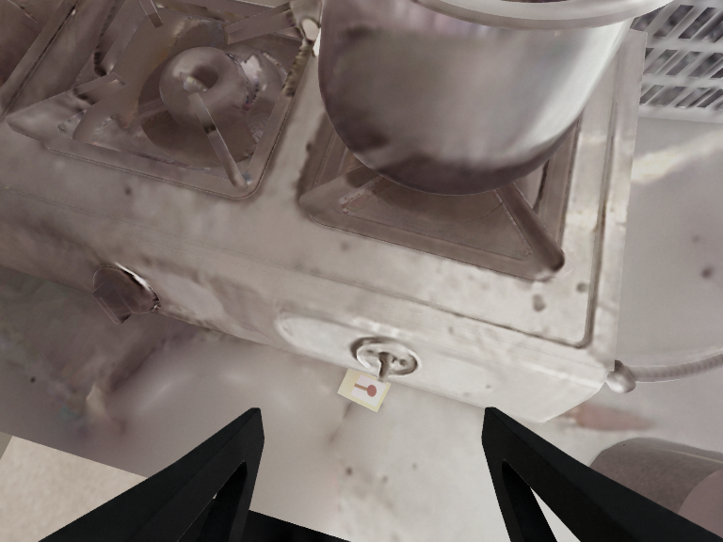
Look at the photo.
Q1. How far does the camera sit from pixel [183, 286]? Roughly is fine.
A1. 25cm

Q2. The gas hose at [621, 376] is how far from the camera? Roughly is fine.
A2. 22cm

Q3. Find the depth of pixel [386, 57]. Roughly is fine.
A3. 14cm

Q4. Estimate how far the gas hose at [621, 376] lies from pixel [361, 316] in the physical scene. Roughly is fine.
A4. 19cm

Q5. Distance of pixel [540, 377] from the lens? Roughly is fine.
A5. 23cm

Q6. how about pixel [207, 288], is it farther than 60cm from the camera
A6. No

